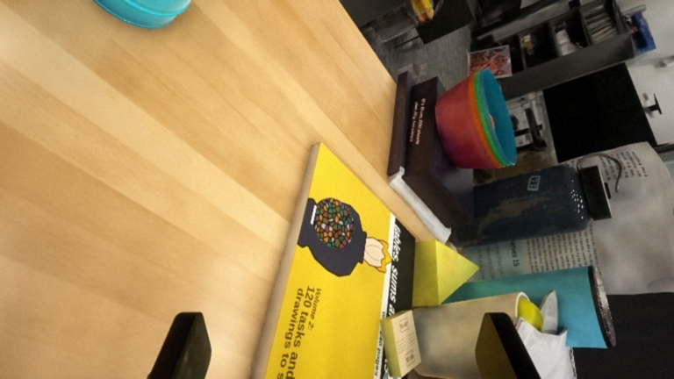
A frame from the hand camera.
Between the dark water bottle at <562, 187> and the yellow book at <334, 306>, the object deeper in the scene is the dark water bottle.
The blue bowl at <498, 104> sits 21.4 inches from the camera.
The camera sees the dark rectangular block at <435, 172> at a depth of 17.9 inches.
